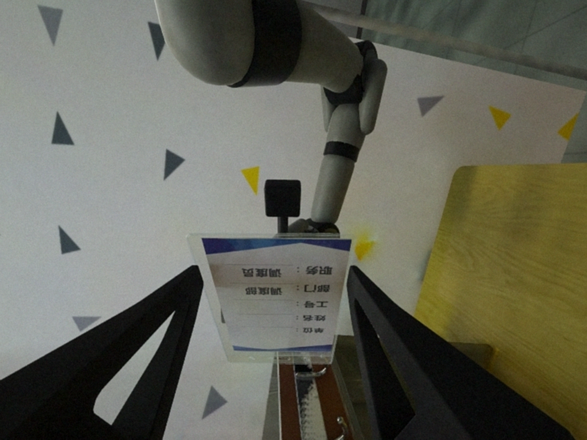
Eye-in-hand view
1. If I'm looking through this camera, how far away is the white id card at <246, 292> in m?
0.120
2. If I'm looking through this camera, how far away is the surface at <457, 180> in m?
0.560
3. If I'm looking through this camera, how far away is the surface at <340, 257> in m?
0.106
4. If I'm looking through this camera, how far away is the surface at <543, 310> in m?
0.363
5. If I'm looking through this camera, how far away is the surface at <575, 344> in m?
0.322
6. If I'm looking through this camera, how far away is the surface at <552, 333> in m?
0.349
